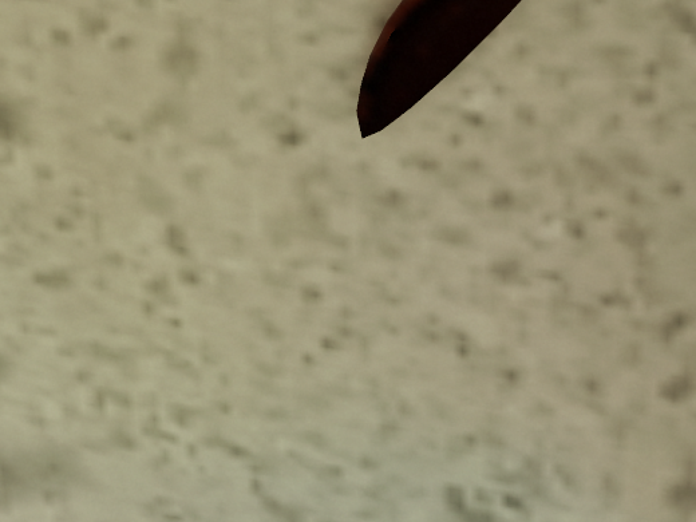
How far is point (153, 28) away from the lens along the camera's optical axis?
1.363 ft

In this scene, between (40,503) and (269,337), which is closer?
(269,337)

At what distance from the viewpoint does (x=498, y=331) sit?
423mm

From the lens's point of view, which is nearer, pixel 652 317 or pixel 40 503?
pixel 652 317

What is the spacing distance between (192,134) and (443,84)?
0.050 metres

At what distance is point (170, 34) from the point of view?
415 millimetres

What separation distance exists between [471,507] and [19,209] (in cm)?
10.5

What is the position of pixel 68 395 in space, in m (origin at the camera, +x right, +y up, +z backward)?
(-0.056, -0.027, -0.458)

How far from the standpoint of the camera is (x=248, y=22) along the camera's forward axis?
40.9 cm

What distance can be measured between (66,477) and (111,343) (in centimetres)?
3.6

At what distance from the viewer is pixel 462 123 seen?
0.406 m

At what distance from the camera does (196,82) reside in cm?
41.8

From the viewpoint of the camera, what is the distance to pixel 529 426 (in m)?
0.430

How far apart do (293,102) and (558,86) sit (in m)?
0.049

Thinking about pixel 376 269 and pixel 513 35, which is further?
pixel 376 269

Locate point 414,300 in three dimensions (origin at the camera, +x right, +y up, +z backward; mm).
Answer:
(12, -7, -425)

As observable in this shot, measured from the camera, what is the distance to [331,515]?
17.84 inches
